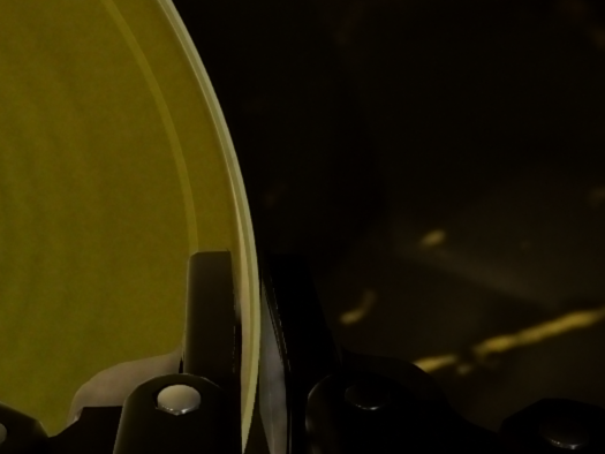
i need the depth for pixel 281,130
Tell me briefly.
Looks like 137 mm.
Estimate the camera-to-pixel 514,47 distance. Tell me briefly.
123 mm from the camera.
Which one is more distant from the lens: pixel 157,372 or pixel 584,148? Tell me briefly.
That's pixel 584,148.
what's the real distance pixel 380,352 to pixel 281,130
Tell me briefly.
Roughly 43 mm in a straight line.
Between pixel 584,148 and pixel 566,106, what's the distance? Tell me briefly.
I get 7 mm.
